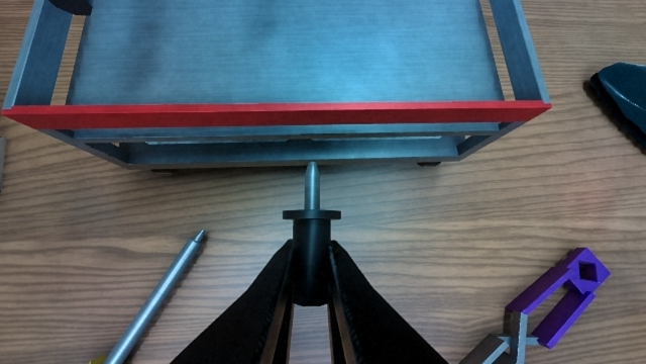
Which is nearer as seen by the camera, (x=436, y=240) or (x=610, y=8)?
(x=436, y=240)

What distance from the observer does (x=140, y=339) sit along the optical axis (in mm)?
176

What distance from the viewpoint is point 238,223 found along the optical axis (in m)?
0.20

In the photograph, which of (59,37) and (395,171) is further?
(395,171)

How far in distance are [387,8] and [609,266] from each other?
267mm

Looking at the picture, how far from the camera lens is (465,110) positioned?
11.8cm

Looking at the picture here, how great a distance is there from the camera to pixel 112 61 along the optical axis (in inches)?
5.48

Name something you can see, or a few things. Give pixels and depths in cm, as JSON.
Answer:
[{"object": "stopper", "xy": [309, 273], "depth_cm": 8.1}]

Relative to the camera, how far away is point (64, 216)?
194mm

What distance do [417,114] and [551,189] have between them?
7.45 inches

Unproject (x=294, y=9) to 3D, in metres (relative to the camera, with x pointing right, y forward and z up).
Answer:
(-0.018, 0.155, 0.105)

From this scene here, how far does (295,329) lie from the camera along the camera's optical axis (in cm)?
18.3

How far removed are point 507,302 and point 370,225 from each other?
0.12 metres

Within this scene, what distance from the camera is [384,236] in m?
0.20

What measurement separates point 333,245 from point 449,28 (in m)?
0.16

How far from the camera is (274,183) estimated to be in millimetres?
209

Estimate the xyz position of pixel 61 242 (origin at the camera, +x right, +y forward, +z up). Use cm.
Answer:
(-19.5, 18.9, -4.5)

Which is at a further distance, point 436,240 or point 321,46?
point 436,240
